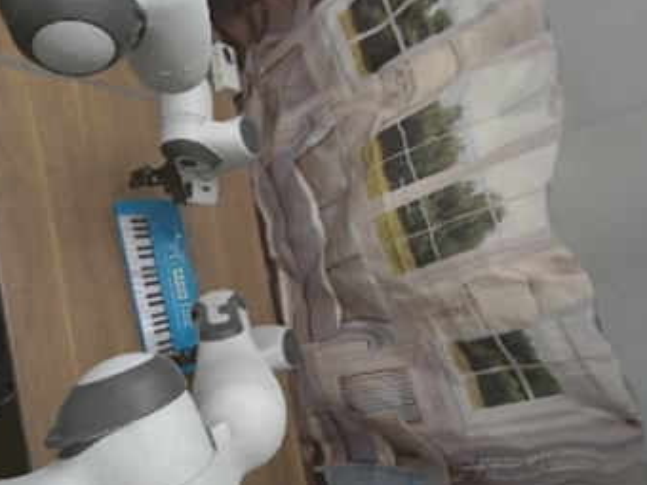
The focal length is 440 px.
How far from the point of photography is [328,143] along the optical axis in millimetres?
1283

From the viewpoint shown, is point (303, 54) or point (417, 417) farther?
point (303, 54)

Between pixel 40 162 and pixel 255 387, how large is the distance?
2.554 ft

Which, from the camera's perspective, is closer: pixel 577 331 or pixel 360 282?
pixel 577 331

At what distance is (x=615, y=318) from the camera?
61.85 inches

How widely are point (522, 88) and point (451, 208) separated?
26.9 centimetres

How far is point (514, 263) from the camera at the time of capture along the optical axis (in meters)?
0.93

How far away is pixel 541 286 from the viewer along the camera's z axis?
3.006 feet

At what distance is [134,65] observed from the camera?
52.7 cm

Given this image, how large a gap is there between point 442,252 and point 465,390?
34.0 cm

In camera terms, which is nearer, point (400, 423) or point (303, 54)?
point (400, 423)

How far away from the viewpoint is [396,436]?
1116 mm

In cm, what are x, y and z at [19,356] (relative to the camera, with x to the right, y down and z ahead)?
(-58.7, 22.1, 77.2)

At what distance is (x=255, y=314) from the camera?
129.9 centimetres

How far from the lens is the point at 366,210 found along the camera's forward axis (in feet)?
3.72

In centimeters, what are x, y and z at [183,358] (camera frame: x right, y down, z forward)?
(-29.0, 24.1, 85.7)

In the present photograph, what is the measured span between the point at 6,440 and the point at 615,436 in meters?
1.78
